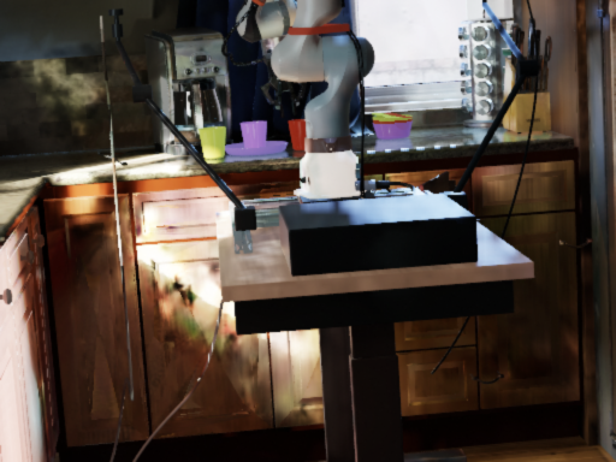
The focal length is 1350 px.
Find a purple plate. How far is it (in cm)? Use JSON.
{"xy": [276, 148], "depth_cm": 381.8}
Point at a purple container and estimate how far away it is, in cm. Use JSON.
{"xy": [400, 132], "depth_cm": 401.1}
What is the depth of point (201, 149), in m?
3.942
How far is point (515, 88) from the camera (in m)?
3.137
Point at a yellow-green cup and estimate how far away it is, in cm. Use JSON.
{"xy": [217, 138], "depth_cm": 376.8}
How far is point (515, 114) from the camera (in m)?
3.933
